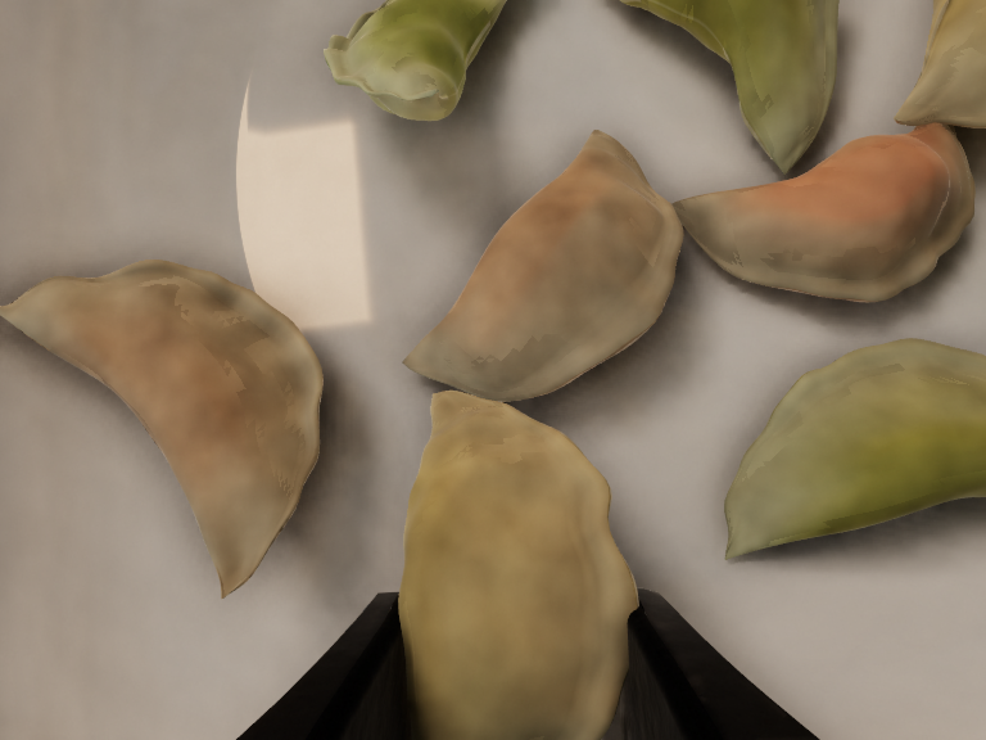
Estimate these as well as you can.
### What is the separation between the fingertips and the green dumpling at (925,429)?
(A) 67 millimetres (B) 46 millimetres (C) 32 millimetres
A

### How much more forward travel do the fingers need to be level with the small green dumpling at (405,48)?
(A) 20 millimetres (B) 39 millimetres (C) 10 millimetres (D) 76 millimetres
B

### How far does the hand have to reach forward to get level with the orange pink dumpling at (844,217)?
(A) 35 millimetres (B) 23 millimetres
A

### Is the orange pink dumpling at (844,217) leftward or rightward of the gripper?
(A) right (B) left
A

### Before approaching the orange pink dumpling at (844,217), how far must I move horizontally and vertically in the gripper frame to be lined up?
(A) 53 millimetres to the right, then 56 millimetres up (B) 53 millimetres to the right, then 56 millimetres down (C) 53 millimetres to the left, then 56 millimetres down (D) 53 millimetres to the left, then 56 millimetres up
A

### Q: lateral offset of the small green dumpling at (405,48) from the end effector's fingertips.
19 millimetres to the left

